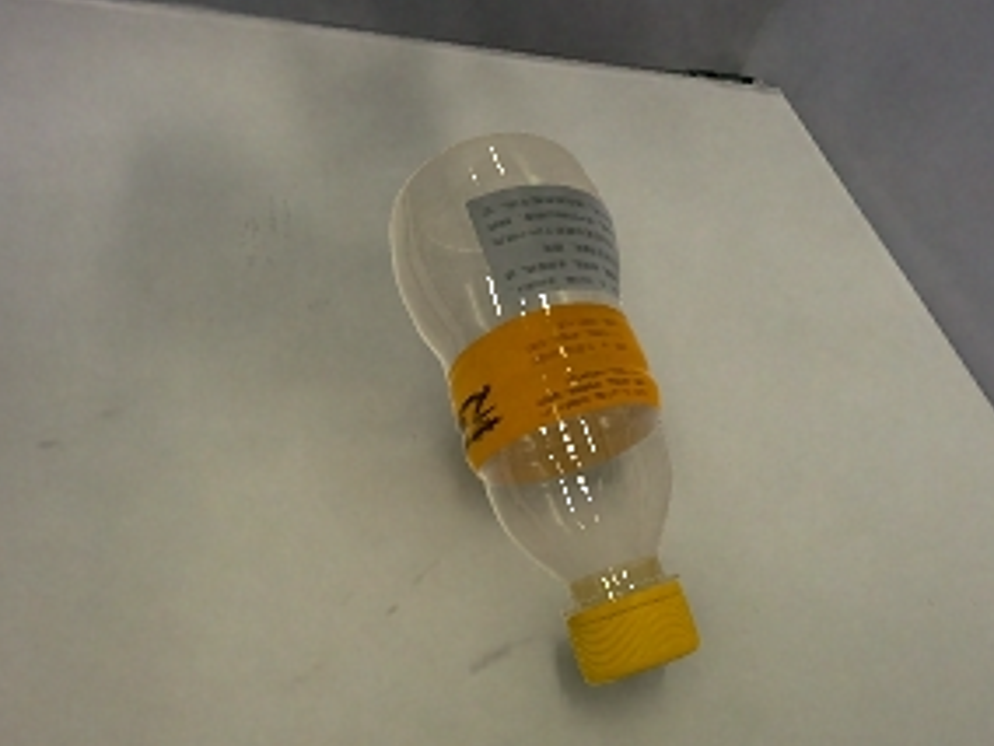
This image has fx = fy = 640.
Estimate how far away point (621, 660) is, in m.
0.148
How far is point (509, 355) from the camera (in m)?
0.160
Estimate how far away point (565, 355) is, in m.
0.158
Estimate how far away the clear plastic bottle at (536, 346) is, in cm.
16.6
